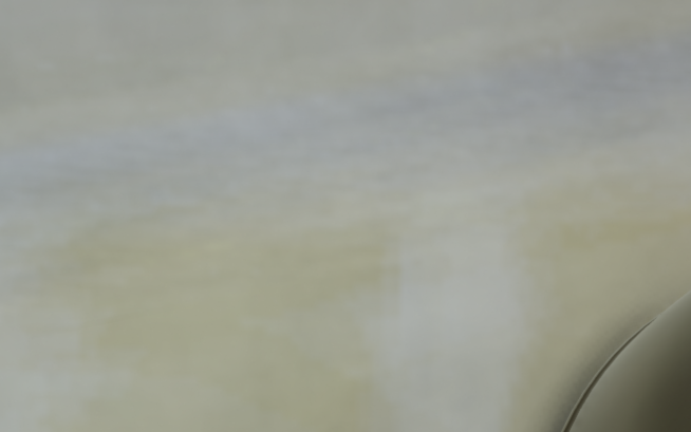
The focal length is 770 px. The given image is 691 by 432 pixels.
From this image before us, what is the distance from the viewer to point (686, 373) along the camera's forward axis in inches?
5.56

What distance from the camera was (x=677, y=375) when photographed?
0.471 ft

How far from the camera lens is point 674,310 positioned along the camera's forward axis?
0.175 meters

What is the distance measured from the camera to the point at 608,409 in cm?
16.8

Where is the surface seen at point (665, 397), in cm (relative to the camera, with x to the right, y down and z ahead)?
(5.7, 3.3, 14.3)

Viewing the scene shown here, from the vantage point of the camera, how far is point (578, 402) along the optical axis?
0.202 m

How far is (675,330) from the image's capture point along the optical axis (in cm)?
15.9

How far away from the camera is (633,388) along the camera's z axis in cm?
16.0

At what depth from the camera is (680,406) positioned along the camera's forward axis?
137 millimetres

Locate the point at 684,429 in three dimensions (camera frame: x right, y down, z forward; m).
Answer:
(0.056, 0.035, 0.133)

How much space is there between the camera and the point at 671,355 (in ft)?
0.497

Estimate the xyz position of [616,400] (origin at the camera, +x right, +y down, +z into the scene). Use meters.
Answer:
(0.056, 0.038, 0.166)
